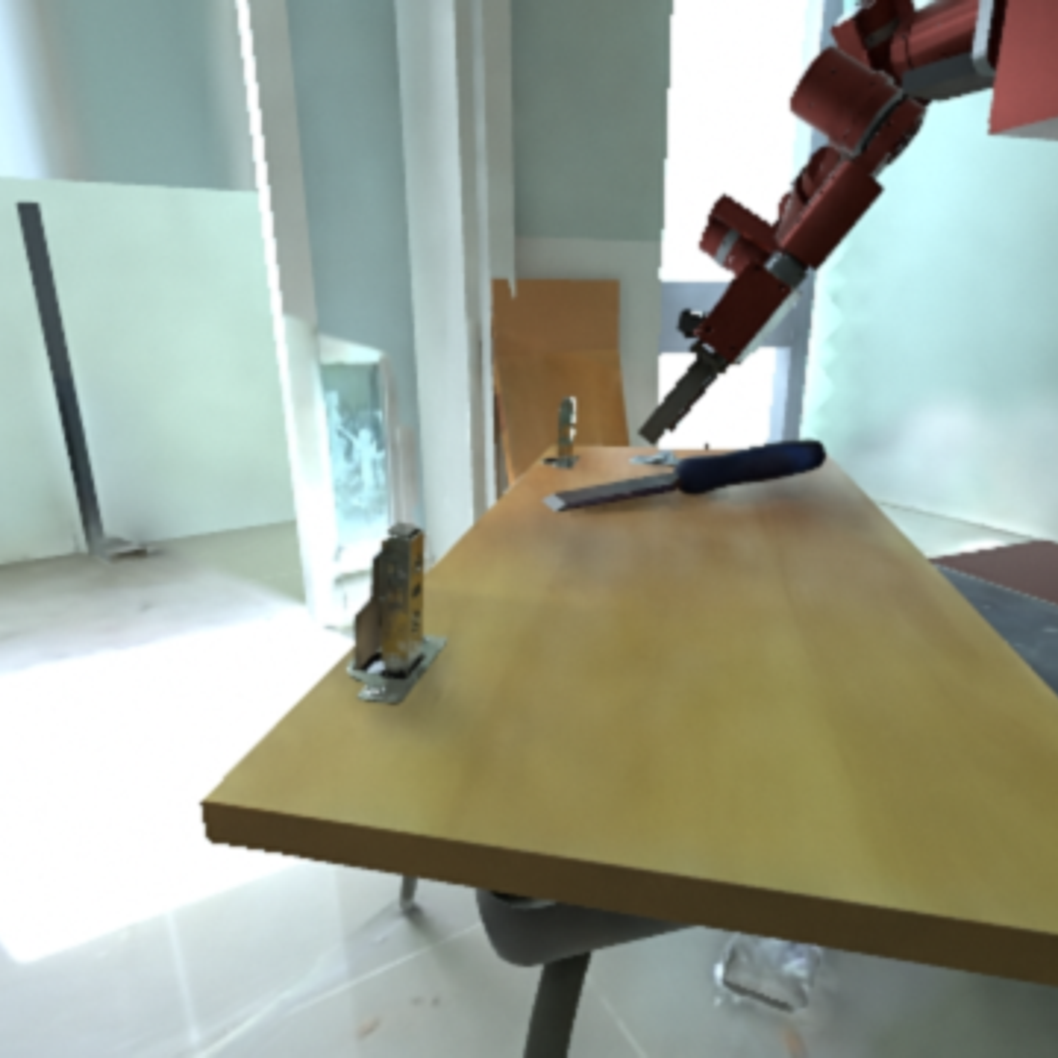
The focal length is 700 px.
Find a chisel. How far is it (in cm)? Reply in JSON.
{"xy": [789, 459], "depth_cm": 58.7}
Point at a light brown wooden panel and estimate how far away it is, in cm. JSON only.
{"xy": [918, 759], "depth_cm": 24.3}
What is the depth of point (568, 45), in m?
1.215
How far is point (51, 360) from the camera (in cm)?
178.4
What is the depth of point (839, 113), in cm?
56.7
